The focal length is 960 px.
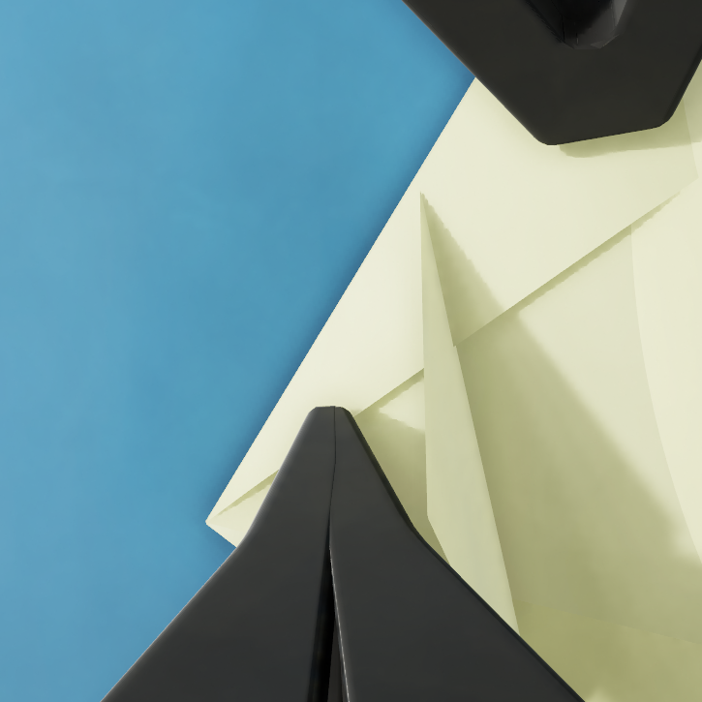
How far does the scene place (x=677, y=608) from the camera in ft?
0.361

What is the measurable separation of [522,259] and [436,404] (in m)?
0.026

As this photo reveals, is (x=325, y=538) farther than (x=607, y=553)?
No

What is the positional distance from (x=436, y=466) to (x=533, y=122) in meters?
0.040

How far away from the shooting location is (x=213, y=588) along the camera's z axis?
0.249ft

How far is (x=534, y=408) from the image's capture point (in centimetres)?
11.4

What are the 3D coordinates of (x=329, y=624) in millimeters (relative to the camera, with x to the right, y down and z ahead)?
(-2, 23, 81)

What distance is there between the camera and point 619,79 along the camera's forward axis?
9.8 centimetres

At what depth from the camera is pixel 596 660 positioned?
11.2cm

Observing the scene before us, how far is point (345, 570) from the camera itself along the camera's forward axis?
78 mm

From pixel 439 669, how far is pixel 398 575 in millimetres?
12

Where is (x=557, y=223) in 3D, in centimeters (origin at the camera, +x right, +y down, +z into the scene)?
(2.4, -1.5, 11.2)

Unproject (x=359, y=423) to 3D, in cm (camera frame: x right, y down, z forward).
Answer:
(0.1, 0.9, 12.0)

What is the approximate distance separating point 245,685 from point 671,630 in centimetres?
6.4

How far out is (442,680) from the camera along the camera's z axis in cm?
6.4

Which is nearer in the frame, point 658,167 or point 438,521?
point 438,521

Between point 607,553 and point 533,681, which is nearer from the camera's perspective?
point 533,681

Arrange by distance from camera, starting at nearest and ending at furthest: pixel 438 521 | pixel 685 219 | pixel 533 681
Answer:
1. pixel 533 681
2. pixel 438 521
3. pixel 685 219

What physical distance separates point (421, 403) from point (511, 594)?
0.97 inches

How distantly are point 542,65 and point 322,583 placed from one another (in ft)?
0.183

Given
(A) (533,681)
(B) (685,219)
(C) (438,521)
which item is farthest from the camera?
(B) (685,219)

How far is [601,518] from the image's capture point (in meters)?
0.112

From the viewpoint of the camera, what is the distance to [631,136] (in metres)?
0.111
